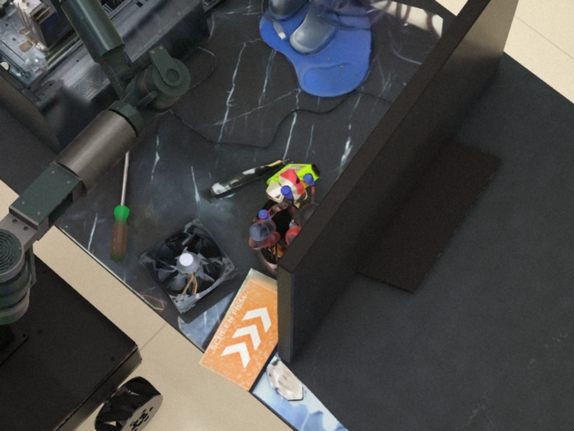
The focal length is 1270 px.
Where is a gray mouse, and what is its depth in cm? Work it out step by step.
Location: (308, 39)
Endpoints: (301, 21), (327, 41)
Apparent size = √((327 - 301)² + (41 - 21)²) = 33 px
Physical size ≈ 6.4 cm
Distance from the camera = focal length × physical size / apparent size = 1270 × 6.4 / 33 = 246.3 cm
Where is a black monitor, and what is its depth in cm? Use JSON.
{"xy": [424, 194], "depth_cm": 233.0}
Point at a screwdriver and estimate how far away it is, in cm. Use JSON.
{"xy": [121, 241], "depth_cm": 223.8}
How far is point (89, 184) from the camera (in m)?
1.747
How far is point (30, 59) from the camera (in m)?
2.373
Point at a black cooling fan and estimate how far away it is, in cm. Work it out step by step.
Location: (207, 258)
Endpoints: (159, 286), (218, 244)
Apparent size = √((218 - 159)² + (286 - 244)²) = 72 px
Physical size ≈ 12.8 cm
Distance from the camera = focal length × physical size / apparent size = 1270 × 12.8 / 72 = 225.8 cm
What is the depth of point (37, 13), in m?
2.283
